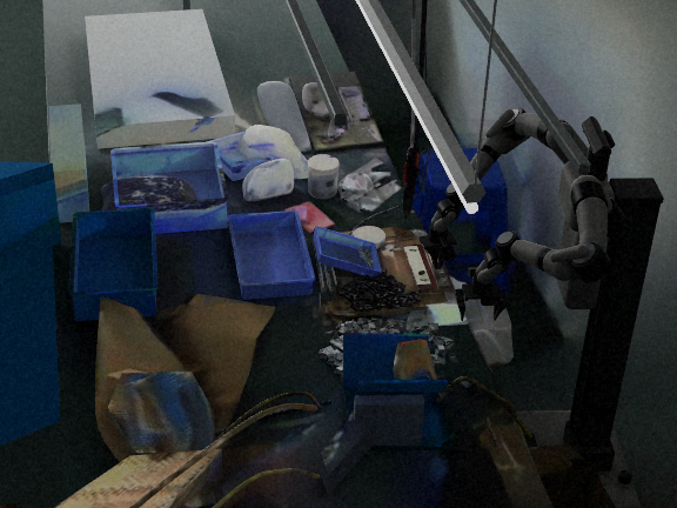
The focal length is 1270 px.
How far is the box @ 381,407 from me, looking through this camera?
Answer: I'd estimate 10.8 feet.
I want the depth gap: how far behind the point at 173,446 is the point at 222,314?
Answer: 1.9 feet.
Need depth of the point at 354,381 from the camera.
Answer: The camera is 11.7 feet from the point at 354,381.
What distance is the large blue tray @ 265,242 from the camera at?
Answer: Around 13.6 feet.
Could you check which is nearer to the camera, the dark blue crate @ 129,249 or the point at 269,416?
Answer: The point at 269,416, it seems.
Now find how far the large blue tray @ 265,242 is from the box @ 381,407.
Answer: approx 3.4 feet
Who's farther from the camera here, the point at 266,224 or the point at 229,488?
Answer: Farther: the point at 266,224
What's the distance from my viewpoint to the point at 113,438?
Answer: It's roughly 10.8 feet from the lens.
